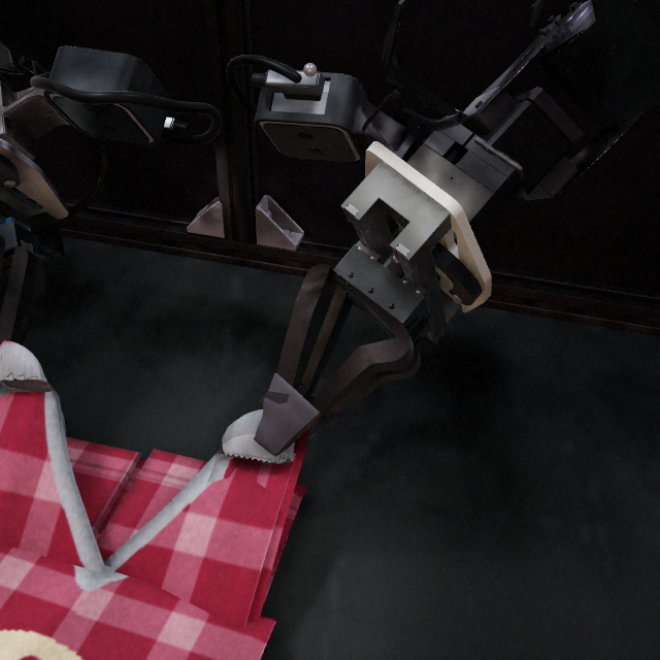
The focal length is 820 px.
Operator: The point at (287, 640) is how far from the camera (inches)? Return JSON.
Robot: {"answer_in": 13}
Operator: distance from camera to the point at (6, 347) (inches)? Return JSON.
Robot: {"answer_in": 15}
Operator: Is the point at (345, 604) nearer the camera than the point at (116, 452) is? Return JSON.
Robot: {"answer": true}
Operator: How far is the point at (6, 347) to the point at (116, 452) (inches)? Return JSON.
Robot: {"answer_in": 3}
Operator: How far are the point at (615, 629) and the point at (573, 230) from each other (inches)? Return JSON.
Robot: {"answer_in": 9}
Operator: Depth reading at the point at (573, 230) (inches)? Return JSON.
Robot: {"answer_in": 19}
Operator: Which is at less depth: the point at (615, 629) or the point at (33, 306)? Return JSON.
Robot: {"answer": "point at (615, 629)"}
